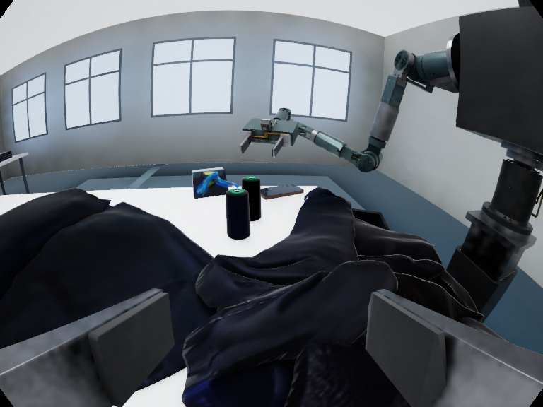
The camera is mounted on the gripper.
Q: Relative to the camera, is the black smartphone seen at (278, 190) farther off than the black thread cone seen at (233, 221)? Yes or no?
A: yes
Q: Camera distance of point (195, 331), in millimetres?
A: roughly 202 mm
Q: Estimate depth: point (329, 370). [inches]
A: roughly 6.3 in
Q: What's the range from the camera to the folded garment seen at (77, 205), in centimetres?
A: roughly 47.3 cm
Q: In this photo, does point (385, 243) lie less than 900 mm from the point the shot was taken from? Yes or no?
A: yes
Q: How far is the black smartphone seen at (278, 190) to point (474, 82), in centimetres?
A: roughly 66.2 cm
